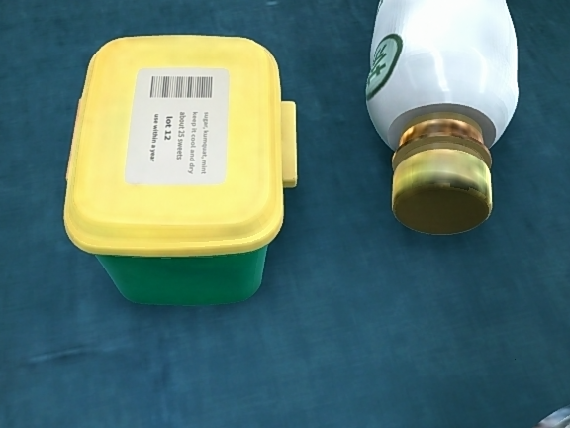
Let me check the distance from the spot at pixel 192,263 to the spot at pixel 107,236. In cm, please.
3.2 cm

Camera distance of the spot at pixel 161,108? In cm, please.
23.3 cm

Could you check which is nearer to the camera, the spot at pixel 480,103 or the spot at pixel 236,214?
The spot at pixel 236,214

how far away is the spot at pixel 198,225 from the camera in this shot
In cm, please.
21.0 cm

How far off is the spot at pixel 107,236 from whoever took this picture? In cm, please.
21.1 cm

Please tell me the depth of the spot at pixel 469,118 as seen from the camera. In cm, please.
26.7 cm

